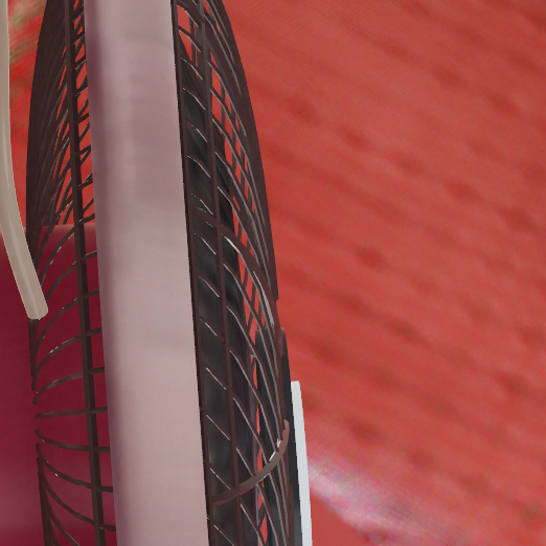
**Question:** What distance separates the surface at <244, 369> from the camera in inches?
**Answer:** 31.6 in

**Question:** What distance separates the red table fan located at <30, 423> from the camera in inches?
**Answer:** 34.0 in

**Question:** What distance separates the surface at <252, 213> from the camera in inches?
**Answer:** 33.0 in

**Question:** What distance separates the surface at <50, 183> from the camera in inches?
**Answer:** 38.2 in

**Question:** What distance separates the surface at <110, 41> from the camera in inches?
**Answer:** 31.4 in

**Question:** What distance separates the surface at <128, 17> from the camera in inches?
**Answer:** 31.6 in

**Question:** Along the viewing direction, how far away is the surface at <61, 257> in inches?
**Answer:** 34.9 in

